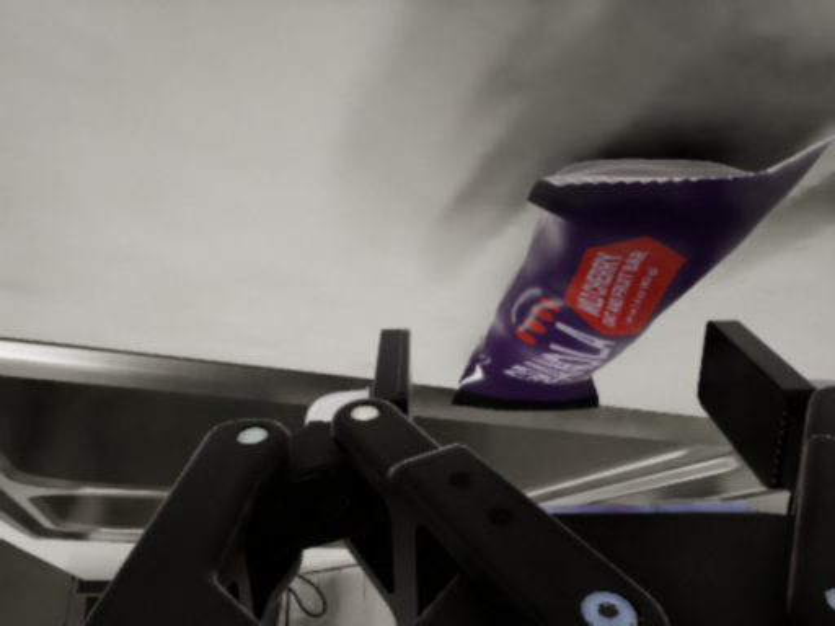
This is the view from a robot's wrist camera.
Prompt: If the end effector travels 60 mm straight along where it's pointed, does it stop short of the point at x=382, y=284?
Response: no

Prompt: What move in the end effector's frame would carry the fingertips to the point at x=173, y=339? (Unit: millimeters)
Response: left 116 mm, down 24 mm, forward 60 mm

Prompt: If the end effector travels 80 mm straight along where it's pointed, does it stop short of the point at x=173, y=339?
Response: no

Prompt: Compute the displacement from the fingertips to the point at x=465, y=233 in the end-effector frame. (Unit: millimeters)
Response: left 21 mm, up 27 mm, forward 8 mm

